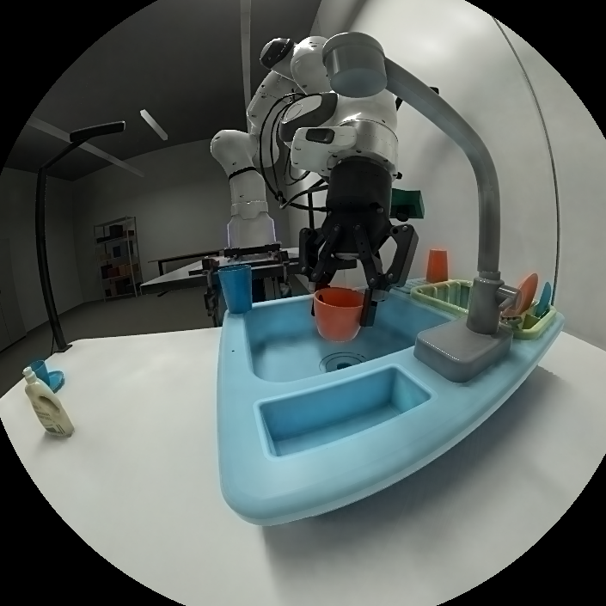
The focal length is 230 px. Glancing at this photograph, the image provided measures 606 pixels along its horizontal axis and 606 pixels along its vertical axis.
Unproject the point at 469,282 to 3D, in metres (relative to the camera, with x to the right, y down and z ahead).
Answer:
(0.269, -0.032, 0.303)

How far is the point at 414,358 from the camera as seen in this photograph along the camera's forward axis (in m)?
0.15

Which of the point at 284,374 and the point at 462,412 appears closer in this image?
the point at 462,412

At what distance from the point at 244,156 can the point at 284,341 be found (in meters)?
0.56

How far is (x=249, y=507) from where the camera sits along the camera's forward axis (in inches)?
2.39

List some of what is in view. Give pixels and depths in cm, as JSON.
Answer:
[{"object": "yellow dish drying rack", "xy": [414, 295], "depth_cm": 27.0}, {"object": "blue cup", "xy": [235, 290], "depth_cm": 25.5}, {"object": "orange cup", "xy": [338, 321], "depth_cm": 21.8}, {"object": "light blue toy sink", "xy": [318, 412], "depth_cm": 13.3}, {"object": "grey toy faucet", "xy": [480, 342], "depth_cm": 12.2}]

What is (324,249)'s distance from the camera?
24.3 centimetres

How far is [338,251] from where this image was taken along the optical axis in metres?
0.24

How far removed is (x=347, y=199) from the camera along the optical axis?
21.1 centimetres

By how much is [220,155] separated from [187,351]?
1.769 ft

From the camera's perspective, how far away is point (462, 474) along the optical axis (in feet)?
0.40

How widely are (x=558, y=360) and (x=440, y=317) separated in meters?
0.28

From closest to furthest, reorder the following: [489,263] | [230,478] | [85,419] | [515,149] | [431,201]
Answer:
1. [230,478]
2. [489,263]
3. [85,419]
4. [515,149]
5. [431,201]

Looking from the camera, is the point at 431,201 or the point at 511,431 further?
the point at 431,201

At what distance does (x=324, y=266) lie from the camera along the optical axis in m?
0.25

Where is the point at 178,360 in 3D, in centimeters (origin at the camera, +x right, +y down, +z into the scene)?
(-22.0, 10.2, 35.7)

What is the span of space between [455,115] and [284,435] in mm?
223

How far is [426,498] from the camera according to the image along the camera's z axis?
0.11 meters
